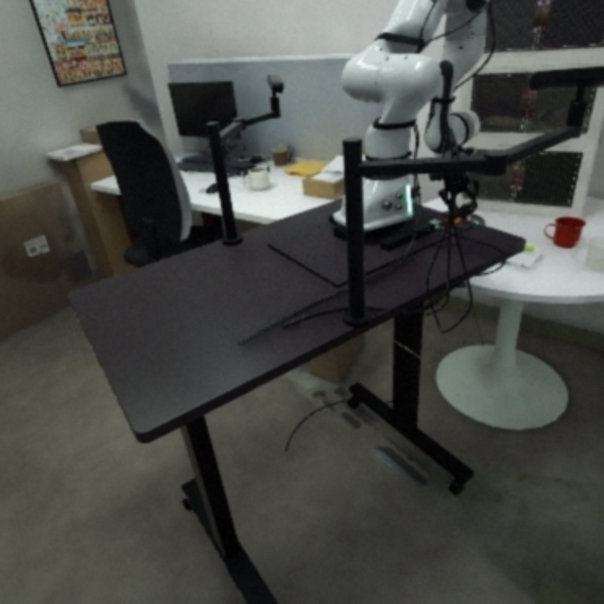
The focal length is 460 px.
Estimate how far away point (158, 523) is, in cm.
166.4
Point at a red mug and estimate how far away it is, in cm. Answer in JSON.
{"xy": [572, 232], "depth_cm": 152.3}
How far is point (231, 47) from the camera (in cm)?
273.1
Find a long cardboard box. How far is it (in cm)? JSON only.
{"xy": [333, 182], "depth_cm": 212.4}
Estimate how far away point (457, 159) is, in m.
0.743
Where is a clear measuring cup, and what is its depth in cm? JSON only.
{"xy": [596, 249], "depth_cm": 138.3}
